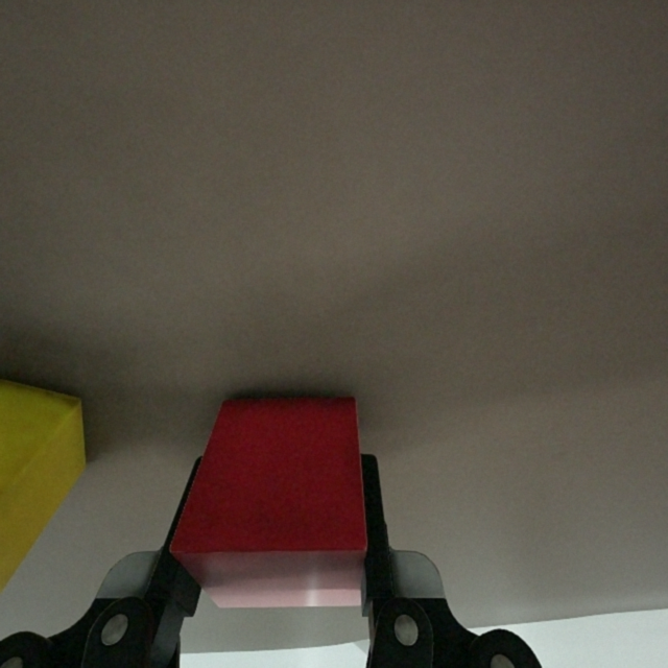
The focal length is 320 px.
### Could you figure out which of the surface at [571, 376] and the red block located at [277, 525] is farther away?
surface at [571, 376]

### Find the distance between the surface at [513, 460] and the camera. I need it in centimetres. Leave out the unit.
13.9

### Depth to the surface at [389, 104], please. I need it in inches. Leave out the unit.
2.5

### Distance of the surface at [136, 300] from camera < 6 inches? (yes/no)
yes

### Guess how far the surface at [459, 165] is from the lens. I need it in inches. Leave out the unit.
2.7

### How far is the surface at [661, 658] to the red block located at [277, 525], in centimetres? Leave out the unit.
78.4

